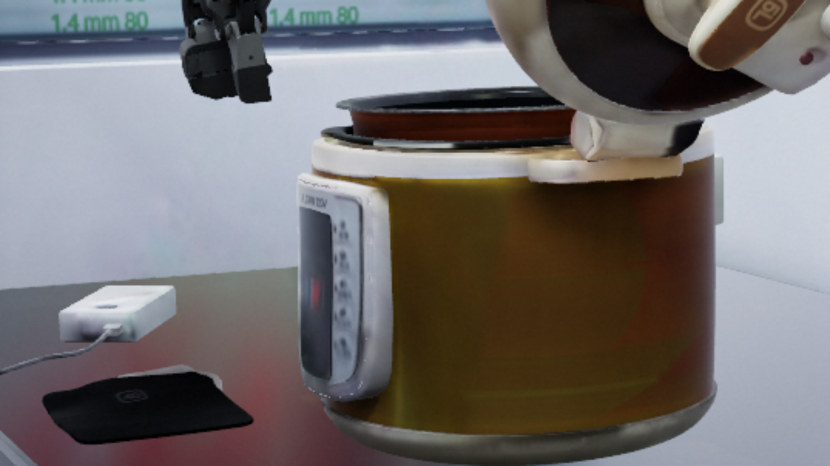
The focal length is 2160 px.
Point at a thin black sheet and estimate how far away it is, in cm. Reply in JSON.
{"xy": [205, 409], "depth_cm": 159.4}
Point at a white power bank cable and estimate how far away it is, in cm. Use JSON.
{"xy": [119, 329], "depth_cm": 188.7}
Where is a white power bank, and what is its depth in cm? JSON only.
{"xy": [93, 315], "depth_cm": 190.1}
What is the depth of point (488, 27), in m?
2.46
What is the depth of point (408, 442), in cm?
140.8
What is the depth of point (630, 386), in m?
1.40
